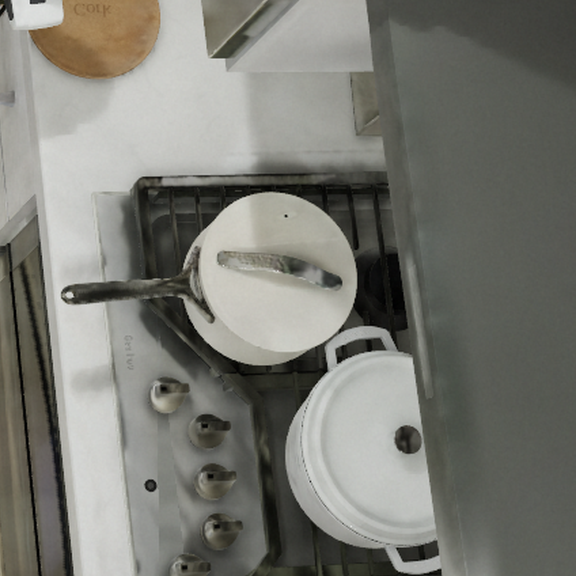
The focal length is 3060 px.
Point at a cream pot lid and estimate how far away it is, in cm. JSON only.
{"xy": [294, 246], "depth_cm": 378.8}
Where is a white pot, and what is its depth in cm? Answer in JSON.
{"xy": [294, 466], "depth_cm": 376.0}
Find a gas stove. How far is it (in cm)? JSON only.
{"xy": [170, 193], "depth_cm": 389.9}
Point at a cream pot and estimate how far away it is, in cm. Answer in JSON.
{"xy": [226, 340], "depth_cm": 377.3}
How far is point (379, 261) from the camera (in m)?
3.968
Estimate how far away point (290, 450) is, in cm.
378.0
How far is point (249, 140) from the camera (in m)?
4.001
